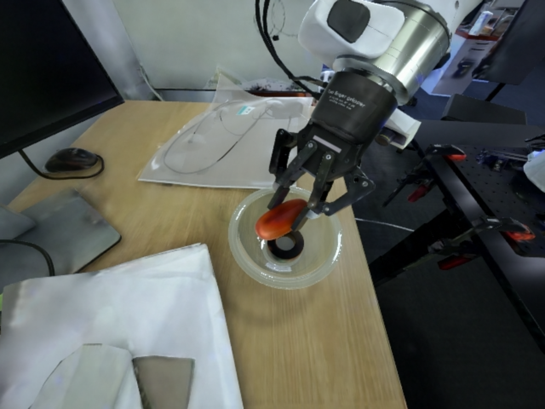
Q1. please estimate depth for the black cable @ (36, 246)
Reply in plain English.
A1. In this image, the depth of the black cable @ (36, 246) is roughly 292 mm.

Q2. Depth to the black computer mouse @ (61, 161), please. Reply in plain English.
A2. The range from the camera to the black computer mouse @ (61, 161) is 437 mm.

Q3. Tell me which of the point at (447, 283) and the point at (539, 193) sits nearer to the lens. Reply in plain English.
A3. Looking at the point at (447, 283) and the point at (539, 193), what sits nearer the lens is the point at (539, 193).

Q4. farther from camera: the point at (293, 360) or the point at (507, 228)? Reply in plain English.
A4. Comparing the point at (293, 360) with the point at (507, 228), the object at greater depth is the point at (507, 228).

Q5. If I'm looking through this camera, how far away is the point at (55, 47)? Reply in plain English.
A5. Measured from the camera, the point at (55, 47) is 240 mm away.

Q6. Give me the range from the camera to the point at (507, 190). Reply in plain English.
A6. Judging by eye, the point at (507, 190) is 410 mm from the camera.

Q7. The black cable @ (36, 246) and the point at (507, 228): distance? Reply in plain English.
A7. Straight-line distance, the black cable @ (36, 246) to the point at (507, 228): 774 mm.

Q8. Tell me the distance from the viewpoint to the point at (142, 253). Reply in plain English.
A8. In camera coordinates, the point at (142, 253) has a depth of 345 mm.

